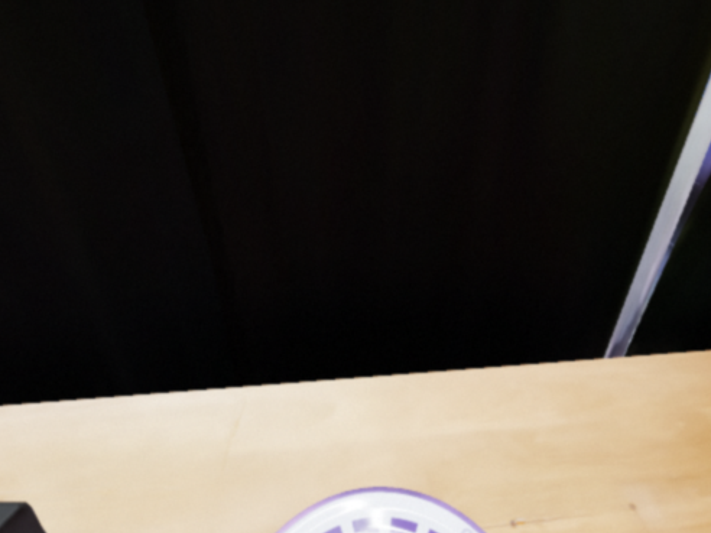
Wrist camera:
Point 12,175 has a depth from the camera of 21.7 inches.
From the lens, point 424,146 is about 23.3 inches away.
The camera's distance to point 172,156 comes out to 20.0 inches.
The distance separating point 424,146 and point 172,156 is roughly 11.4 inches.
The distance between the lens and point 269,45 is 21.3 inches.
Measured from the camera, point 480,119 is 23.0 inches away.
Point 419,116 appears at a camera distance of 22.6 inches.
